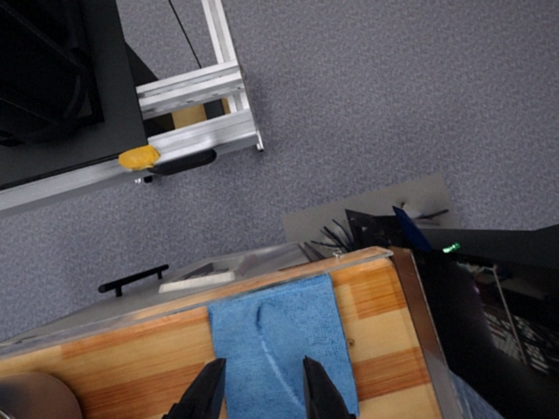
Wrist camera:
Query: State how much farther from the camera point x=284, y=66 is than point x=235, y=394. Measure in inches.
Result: 26.1
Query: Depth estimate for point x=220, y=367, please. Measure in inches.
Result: 5.1
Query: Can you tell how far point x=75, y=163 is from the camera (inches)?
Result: 7.2
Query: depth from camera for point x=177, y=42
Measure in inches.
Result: 33.5
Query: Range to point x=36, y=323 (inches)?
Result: 30.8
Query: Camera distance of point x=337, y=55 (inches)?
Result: 32.5
